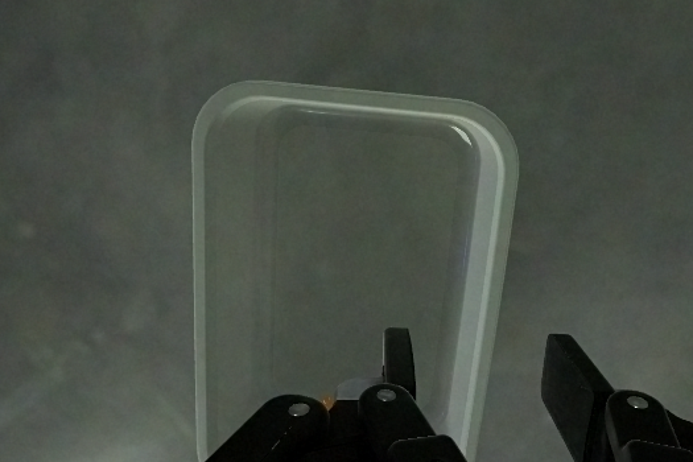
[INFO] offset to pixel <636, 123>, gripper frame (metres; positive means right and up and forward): 0.07, 0.07, 0.06
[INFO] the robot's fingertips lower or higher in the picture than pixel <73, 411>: higher
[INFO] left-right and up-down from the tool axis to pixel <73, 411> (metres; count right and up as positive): -0.17, -0.07
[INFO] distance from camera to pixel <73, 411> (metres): 0.26
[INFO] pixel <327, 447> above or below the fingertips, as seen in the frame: below
